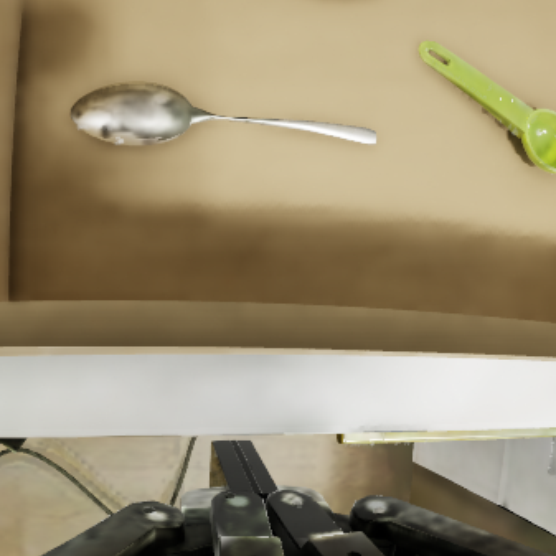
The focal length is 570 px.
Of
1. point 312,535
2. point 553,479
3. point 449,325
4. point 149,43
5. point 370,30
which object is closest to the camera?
point 312,535

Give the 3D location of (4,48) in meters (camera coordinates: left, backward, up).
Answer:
(0.118, -0.229, 0.113)

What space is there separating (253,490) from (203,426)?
0.77 inches

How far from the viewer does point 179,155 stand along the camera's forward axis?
0.917ft

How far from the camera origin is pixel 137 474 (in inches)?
37.45

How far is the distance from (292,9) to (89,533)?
295mm

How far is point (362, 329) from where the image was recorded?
0.173 meters

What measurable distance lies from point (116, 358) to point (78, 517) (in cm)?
95.2

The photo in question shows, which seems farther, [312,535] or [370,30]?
[370,30]

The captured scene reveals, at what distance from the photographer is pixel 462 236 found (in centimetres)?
31.9

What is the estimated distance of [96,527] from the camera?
97mm

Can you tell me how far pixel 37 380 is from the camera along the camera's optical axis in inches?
4.53

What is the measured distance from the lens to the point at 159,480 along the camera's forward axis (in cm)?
96.1

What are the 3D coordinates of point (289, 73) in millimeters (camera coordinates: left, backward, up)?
(-10, -299, 111)

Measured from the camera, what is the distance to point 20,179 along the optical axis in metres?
0.258

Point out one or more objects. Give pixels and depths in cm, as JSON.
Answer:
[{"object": "steel spoon", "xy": [146, 113], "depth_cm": 26.6}]

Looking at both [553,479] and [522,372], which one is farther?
[553,479]

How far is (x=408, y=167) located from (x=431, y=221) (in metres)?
0.032
